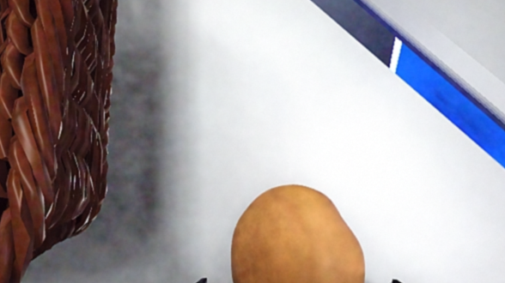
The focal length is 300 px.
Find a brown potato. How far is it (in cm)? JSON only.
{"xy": [312, 263], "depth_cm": 11.9}
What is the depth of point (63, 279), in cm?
21.3
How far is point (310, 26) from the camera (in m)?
0.218
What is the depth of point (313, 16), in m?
0.219
